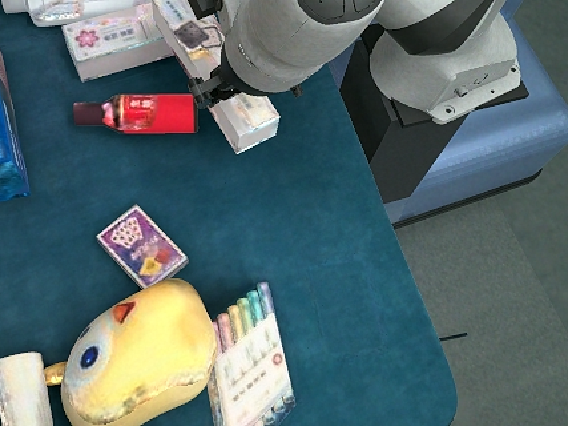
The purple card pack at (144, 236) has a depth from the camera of 77.0 cm.
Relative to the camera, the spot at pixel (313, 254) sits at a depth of 80.5 cm.
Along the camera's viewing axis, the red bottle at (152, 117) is 80.4 cm out.
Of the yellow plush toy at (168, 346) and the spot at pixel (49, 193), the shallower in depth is the yellow plush toy at (168, 346).
